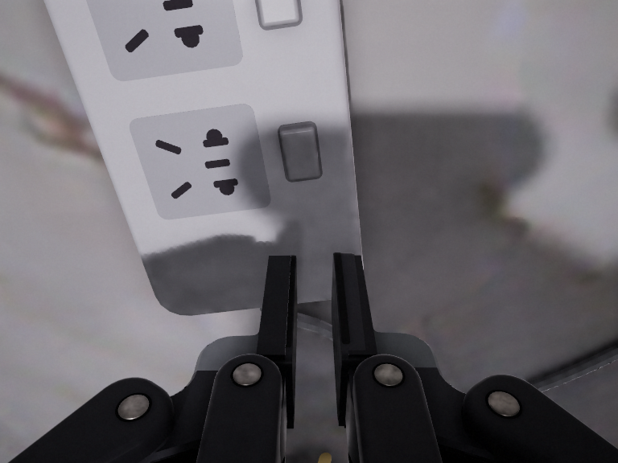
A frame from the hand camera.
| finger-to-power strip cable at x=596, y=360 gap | 0.163m. |
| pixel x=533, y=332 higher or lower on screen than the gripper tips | Lower. |
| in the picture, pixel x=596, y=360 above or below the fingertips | Below. |
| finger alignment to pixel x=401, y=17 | 0.027m to the right, 0.058m up. |
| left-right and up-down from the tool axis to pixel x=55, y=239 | 0.100m to the left, 0.021m down. |
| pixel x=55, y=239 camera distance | 0.184m. |
